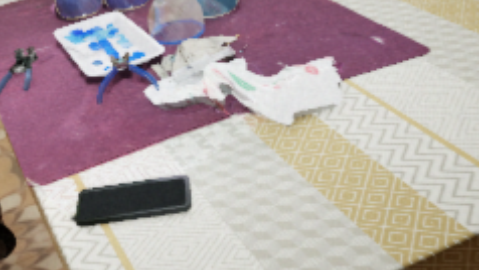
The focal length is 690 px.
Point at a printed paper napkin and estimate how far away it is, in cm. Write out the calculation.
Position in the image: (292, 89)
Endpoints: (201, 97), (340, 90)
Size in pixels = √((340 − 201)² + (97 − 90)²) = 139 px
Physical size ≈ 22.5 cm
Distance from the camera = focal length × physical size ÷ size in pixels = 690 × 22.5 ÷ 139 = 111.7 cm
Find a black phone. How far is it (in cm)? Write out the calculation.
Position in the image: (149, 200)
Endpoints: (76, 208), (191, 192)
Size in pixels = √((191 − 76)² + (208 − 192)²) = 116 px
Physical size ≈ 15.9 cm
Distance from the camera = focal length × physical size ÷ size in pixels = 690 × 15.9 ÷ 116 = 94.6 cm
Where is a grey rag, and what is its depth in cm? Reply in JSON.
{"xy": [188, 55], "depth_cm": 126.1}
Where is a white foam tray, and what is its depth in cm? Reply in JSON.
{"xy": [137, 41], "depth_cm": 138.3}
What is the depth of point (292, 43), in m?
1.285
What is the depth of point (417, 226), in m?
0.821
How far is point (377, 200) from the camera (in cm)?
87.3
